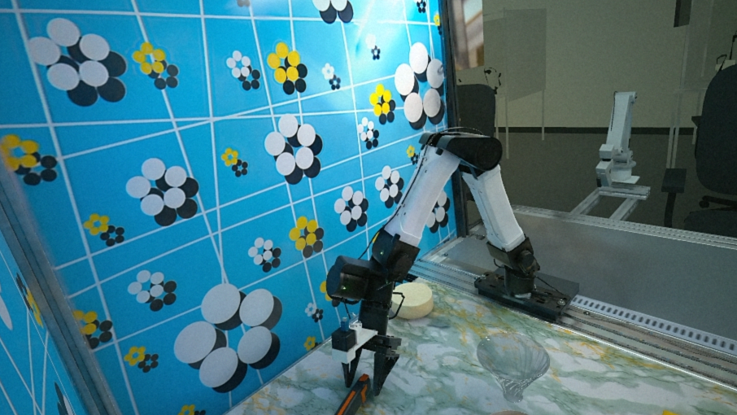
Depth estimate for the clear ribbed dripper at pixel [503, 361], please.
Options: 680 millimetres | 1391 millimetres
680 millimetres
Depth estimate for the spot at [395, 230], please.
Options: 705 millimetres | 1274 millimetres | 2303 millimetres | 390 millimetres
705 millimetres
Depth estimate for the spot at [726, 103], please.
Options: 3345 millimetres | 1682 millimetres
1682 millimetres
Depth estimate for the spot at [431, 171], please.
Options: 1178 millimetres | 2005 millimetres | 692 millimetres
692 millimetres
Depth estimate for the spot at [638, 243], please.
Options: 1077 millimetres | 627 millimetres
1077 millimetres
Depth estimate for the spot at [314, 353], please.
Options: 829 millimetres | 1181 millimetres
829 millimetres
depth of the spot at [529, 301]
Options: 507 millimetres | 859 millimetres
859 millimetres
